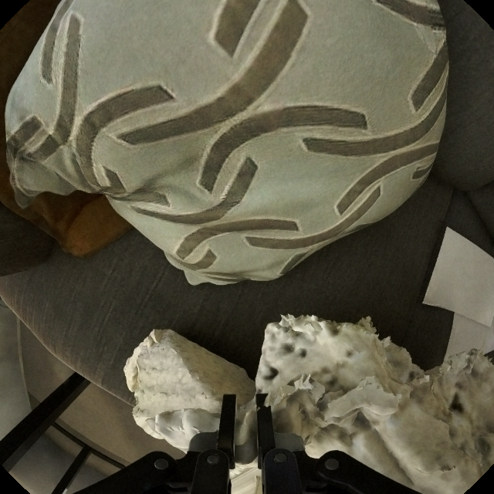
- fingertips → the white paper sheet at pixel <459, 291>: 0.444 m
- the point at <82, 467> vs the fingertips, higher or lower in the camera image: lower
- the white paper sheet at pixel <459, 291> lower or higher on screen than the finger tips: higher
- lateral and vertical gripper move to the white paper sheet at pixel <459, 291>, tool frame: right: 0.403 m and down: 0.020 m
